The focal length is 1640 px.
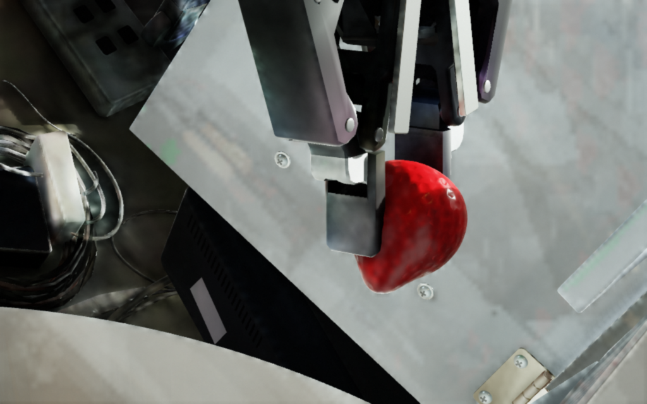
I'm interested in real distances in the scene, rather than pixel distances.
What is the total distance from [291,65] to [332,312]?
1.117 ft

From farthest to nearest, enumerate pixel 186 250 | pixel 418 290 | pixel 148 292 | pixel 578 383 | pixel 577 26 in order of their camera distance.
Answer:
pixel 148 292 > pixel 186 250 > pixel 418 290 > pixel 577 26 > pixel 578 383

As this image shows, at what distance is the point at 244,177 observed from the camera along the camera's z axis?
844 mm

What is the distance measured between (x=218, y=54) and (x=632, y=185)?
22.0 cm

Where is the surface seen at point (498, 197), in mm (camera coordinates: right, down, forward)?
(83, -2, 771)

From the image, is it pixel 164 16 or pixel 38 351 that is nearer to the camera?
pixel 38 351

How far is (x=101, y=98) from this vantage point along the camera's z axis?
2.07 m

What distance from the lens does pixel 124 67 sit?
211.8cm

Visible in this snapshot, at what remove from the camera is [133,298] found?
1897mm

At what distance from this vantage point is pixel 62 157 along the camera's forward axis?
1927 mm

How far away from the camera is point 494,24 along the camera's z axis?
60.8 cm

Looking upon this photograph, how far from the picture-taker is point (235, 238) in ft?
5.65

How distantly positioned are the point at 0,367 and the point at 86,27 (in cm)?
136.3

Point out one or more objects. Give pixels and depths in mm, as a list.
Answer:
- white power supply [61, 175]: 1908 mm
- red fruit [438, 219]: 570 mm

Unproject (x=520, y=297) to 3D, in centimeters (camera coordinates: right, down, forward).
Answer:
(9.5, 4.6, 78.8)

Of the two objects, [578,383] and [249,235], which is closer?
[578,383]

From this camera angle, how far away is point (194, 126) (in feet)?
2.78

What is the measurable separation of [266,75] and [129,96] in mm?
1572
